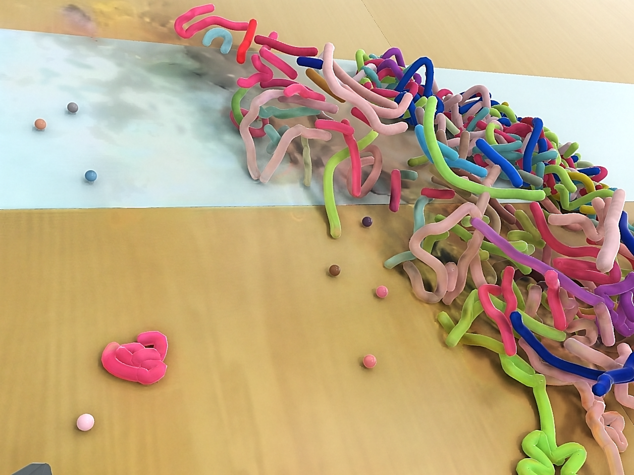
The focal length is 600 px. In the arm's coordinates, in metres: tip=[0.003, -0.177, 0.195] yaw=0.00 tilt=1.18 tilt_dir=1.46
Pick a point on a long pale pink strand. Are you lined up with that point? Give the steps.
Long pale pink strand: at (597, 405)
Where the gripper would land if lowered vertically: below the picture
Offset right in the picture ≈ 0.192 m
Offset up in the picture ≈ 0.132 m
Picture right, in the arm's axes = (cos(yaw), sin(yaw)) = (cos(0.00), sin(0.00)) = (1.000, 0.000)
Picture up, in the arm's axes = (-sin(yaw), cos(yaw)) = (0.000, 1.000)
Move = offset right × picture right + offset up × picture up = 0.192 × (1.000, 0.000) + 0.132 × (0.000, 1.000) = (0.192, 0.132) m
Goal = tip + move = (0.003, -0.177) + (0.192, 0.132) = (0.195, -0.045) m
Length of the move = √(0.192² + 0.132²) = 0.233 m
Lined up (within 0.02 m)? 0.233 ≥ 0.02, so no
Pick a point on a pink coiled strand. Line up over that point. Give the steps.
Pink coiled strand: at (125, 355)
Where the gripper would land if lowered vertically: below the picture
Offset right in the picture ≈ -0.063 m
Offset up in the picture ≈ 0.120 m
Picture right, in the arm's axes = (cos(yaw), sin(yaw)) = (cos(0.00), sin(0.00)) = (1.000, 0.000)
Picture up, in the arm's axes = (-sin(yaw), cos(yaw)) = (0.000, 1.000)
Move = offset right × picture right + offset up × picture up = -0.063 × (1.000, 0.000) + 0.120 × (0.000, 1.000) = (-0.063, 0.120) m
Goal = tip + move = (0.003, -0.177) + (-0.063, 0.120) = (-0.060, -0.057) m
Length of the move = √((-0.063)² + 0.120²) = 0.136 m
Lined up before moving (within 0.02 m)? 0.136 ≥ 0.02, so no
